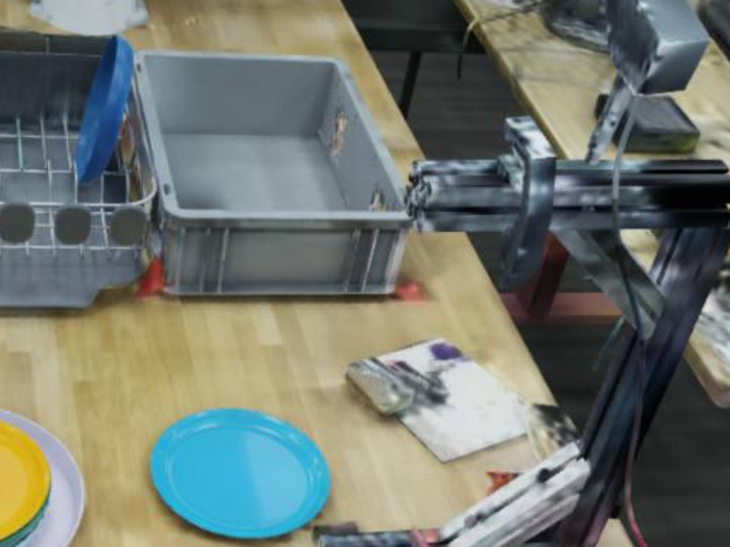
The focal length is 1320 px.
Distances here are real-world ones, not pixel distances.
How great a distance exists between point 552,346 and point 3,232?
5.340 ft

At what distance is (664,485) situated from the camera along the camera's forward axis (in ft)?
8.238

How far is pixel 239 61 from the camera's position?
1.765 meters

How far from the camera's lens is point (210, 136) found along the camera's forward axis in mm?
1817

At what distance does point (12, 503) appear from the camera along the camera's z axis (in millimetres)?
1162

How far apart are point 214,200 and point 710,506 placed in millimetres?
1262

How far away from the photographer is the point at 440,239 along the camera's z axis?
171.4 cm

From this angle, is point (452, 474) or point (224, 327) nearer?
point (452, 474)

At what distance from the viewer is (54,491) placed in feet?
4.029

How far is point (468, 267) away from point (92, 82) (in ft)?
1.741

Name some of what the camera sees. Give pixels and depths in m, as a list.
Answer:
- white rectangular slab [446, 396]: 1.450 m
- blue plate [268, 461]: 1.317 m

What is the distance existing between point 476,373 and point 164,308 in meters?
0.358

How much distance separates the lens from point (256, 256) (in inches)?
59.46

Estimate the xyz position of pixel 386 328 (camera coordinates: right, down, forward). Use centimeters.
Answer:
(2.5, 6.4, 153.8)

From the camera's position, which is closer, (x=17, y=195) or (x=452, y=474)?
(x=452, y=474)

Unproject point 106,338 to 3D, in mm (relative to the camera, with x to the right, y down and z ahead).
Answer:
(-283, 71, 1429)

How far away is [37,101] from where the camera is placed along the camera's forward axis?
1.656 meters
